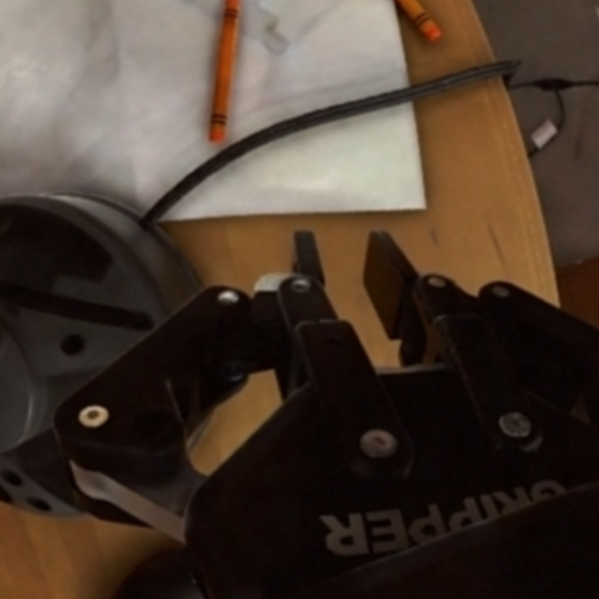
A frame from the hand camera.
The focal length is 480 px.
the orange crayon seen at (x=425, y=23) distance from viewpoint (centimetres): 21
less depth (the black cord seen at (x=333, y=113) vs the surface at (x=170, y=443)): surface at (x=170, y=443)
the surface at (x=80, y=454) distance from viewpoint (centimetres): 7
farther from camera (the surface at (x=203, y=144) vs the surface at (x=291, y=456)): surface at (x=203, y=144)
depth at the surface at (x=462, y=48) (centimetres): 22
spatial distance the orange crayon seen at (x=425, y=23) to the black cord seen at (x=333, y=113) (centimetres): 7
measured distance the surface at (x=291, y=456) to the surface at (x=80, y=454) (centimetres): 3
